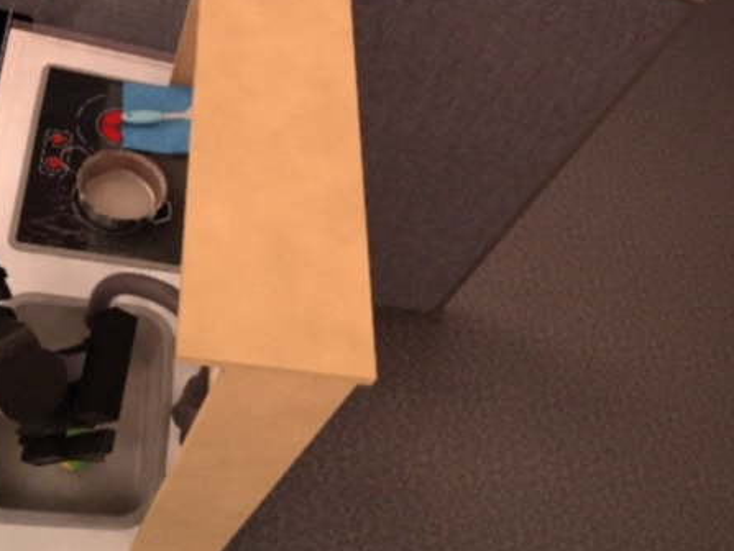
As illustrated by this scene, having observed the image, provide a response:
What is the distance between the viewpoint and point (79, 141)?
1.04 m

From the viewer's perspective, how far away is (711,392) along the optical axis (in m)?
2.10

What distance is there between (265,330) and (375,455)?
1.25 meters

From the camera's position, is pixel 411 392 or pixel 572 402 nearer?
pixel 411 392

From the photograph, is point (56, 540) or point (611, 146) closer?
point (56, 540)

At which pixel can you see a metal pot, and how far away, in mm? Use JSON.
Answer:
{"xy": [114, 177], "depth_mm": 1025}

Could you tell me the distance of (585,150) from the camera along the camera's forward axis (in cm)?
241.5

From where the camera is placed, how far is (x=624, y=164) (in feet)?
8.01

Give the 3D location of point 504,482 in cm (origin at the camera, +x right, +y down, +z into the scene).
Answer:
(27.5, 41.5, 176.1)

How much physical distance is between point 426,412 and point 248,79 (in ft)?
4.20

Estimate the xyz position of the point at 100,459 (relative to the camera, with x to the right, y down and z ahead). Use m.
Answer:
(-0.251, 0.175, 0.824)

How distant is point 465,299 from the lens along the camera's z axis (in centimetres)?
197.9

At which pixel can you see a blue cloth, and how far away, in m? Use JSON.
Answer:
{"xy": [161, 143], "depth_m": 1.074}

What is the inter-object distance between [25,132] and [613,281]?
1.55 m

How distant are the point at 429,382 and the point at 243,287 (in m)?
1.36

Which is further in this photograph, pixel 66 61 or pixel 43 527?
pixel 66 61

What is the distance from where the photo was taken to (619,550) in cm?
177.4

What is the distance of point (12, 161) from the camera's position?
0.99 metres

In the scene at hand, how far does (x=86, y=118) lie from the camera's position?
105.7cm
